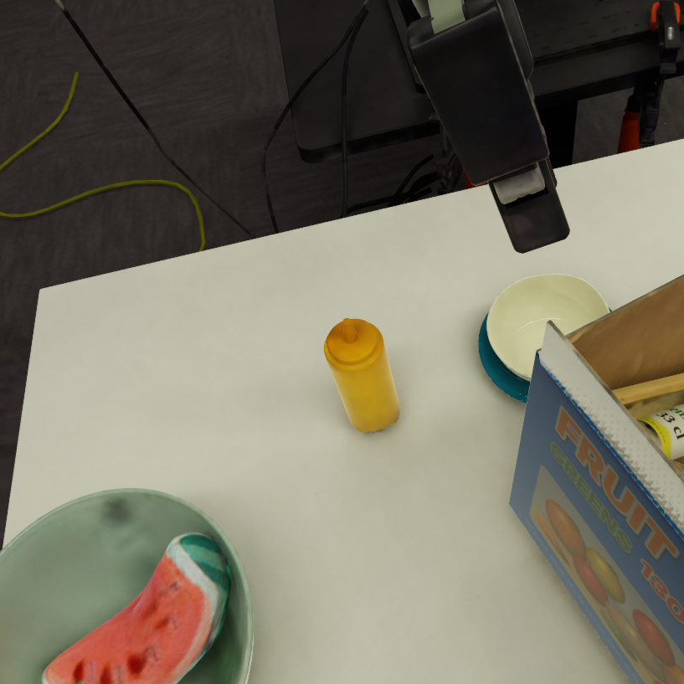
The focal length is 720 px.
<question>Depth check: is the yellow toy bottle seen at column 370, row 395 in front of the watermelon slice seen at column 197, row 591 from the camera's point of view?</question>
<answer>No</answer>
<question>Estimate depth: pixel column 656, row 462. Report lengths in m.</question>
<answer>0.228 m</answer>
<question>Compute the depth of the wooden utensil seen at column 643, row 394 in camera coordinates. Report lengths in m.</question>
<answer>0.350 m</answer>
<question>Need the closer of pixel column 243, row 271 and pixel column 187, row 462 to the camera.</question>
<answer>Pixel column 187, row 462</answer>
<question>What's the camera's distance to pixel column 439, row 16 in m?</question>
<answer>0.198 m</answer>
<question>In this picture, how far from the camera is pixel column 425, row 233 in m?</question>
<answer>0.595 m</answer>
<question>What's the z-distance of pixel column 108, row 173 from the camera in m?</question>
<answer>1.935 m</answer>
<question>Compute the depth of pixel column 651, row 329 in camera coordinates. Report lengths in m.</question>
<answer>0.343 m</answer>
